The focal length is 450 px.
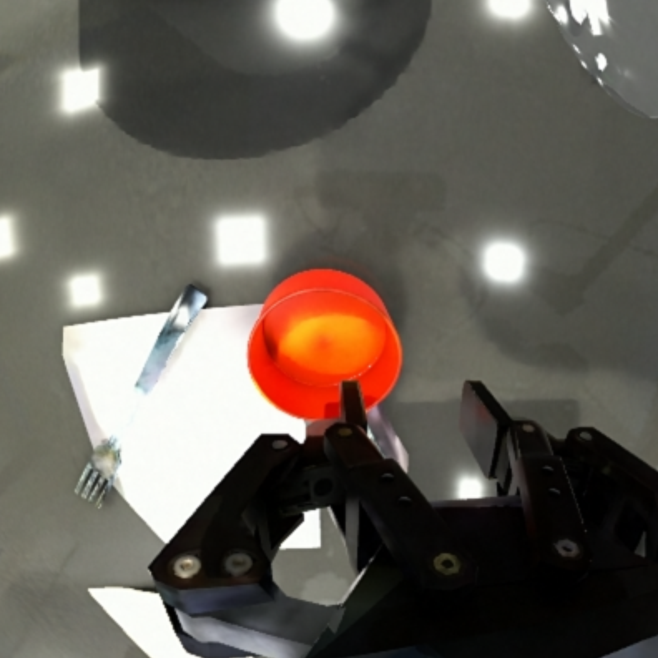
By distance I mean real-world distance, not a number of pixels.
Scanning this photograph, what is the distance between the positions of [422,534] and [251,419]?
0.654 ft

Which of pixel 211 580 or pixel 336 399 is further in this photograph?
pixel 336 399

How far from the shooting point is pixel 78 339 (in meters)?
0.252

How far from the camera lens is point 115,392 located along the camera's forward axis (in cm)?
26.3

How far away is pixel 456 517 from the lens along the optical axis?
90 mm

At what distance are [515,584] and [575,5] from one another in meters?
0.262

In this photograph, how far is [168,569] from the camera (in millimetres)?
71

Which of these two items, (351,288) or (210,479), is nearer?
(351,288)

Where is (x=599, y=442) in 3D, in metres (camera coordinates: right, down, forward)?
(0.082, 0.031, 0.114)

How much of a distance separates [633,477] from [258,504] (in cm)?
10.0

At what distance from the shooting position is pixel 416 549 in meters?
0.072

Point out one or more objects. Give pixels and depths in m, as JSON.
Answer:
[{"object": "red measuring cup", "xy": [359, 344], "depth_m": 0.241}, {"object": "silver fork", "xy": [183, 318], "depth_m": 0.238}]

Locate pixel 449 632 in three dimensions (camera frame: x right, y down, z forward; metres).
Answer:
(0.020, 0.049, 0.059)

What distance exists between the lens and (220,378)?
25.6cm

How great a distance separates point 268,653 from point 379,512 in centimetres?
3.7

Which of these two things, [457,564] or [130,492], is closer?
[457,564]

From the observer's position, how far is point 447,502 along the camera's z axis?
0.314ft

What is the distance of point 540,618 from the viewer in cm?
6.0
